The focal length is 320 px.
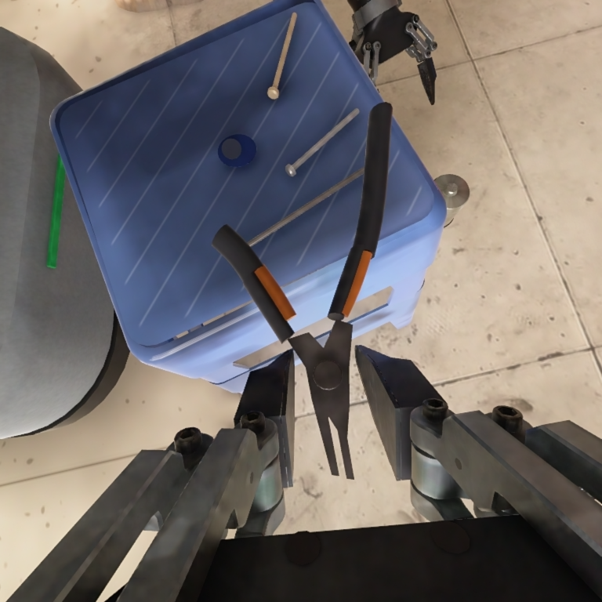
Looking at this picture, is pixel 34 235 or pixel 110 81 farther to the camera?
pixel 34 235

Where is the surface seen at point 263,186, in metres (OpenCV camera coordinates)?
(-0.025, -0.078, 0.219)

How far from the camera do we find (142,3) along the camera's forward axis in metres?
0.711

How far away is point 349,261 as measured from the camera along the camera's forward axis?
13.3 centimetres

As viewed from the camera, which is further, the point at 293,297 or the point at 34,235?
the point at 34,235

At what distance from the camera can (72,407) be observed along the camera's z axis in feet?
1.549

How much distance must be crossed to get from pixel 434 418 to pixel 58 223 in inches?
19.03

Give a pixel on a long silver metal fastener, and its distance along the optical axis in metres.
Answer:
(346,120), 0.214 metres

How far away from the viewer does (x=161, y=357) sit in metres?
0.202

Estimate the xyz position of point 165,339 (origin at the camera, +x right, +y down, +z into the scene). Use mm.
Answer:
(-85, 24, 200)

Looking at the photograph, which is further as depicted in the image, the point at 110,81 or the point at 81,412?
the point at 81,412

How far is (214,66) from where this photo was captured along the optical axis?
0.240m

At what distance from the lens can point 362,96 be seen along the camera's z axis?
228 millimetres

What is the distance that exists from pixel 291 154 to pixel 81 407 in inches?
18.98

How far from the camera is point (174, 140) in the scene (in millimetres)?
229

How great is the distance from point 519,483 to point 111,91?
1.049 ft

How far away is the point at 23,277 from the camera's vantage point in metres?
0.358

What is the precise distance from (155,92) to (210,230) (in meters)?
0.121
